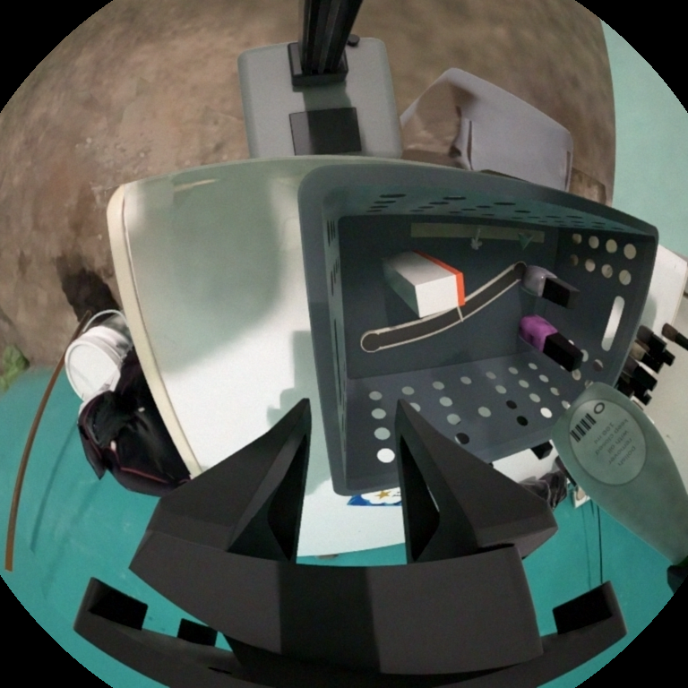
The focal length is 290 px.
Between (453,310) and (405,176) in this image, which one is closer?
(405,176)

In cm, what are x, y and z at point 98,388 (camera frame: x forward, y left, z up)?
(73.7, 86.7, -15.6)

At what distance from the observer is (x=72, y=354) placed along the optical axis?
66.5 centimetres

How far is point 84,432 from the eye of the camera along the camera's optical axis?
1.595ft

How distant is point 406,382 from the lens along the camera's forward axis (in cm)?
25.5

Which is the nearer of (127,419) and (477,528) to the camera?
(477,528)

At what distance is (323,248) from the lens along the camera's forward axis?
10.0 centimetres

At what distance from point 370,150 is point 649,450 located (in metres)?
0.907

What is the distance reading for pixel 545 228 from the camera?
0.214 meters

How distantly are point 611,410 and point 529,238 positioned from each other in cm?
16.8

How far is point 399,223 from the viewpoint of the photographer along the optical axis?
0.200 m

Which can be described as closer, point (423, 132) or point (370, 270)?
point (370, 270)

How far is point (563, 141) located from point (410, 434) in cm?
97.5

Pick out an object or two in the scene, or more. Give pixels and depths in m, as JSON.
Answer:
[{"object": "pale green bottle", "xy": [614, 443], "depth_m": 0.104}, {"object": "purple nail polish bottle", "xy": [529, 331], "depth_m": 0.242}, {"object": "grey plastic basket", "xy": [439, 228], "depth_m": 0.204}, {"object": "curved nail file", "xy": [465, 310], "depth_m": 0.240}]

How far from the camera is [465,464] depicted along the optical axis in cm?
6.0

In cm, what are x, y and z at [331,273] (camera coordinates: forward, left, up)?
(13.5, 0.6, 3.4)

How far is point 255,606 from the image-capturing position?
29mm

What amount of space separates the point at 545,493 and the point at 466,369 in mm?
376
